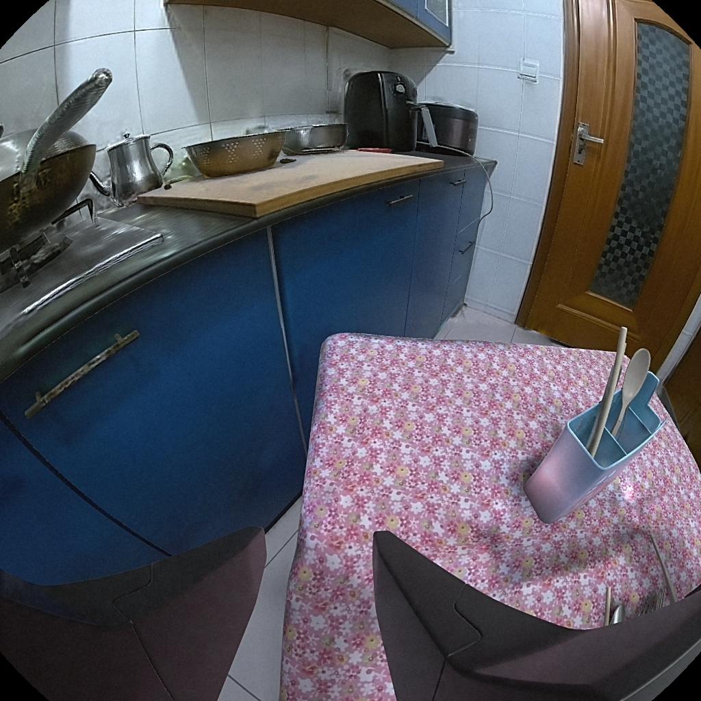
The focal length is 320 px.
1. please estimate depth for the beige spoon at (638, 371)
about 25 centimeters
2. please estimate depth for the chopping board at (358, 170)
about 50 centimeters
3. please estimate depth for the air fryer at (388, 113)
about 79 centimeters
